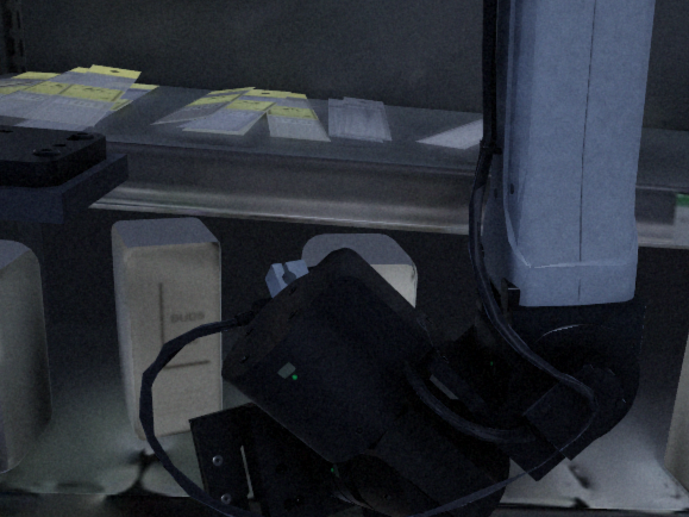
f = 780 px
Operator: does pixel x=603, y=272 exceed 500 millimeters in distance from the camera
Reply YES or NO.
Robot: NO
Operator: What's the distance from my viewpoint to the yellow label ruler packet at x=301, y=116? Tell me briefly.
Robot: The camera is 650 millimeters from the yellow label ruler packet at x=301, y=116.
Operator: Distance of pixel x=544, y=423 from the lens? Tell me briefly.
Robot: It's about 293 millimeters away.
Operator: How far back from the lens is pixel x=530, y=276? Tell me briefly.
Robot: It's 292 millimeters away.
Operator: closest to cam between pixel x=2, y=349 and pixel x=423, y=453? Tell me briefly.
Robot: pixel x=423, y=453
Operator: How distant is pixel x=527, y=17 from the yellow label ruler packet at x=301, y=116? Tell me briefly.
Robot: They're about 392 millimeters apart.
